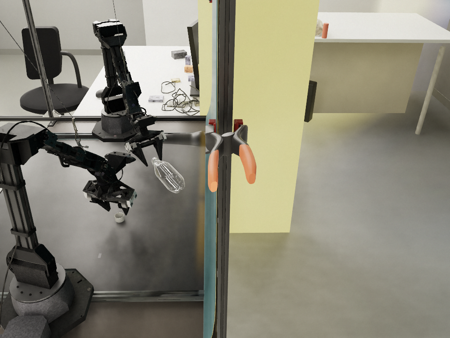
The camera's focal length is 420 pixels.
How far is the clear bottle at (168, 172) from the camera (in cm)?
149.3
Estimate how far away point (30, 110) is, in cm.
268.7
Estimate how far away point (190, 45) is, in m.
2.123
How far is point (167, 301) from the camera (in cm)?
106.6
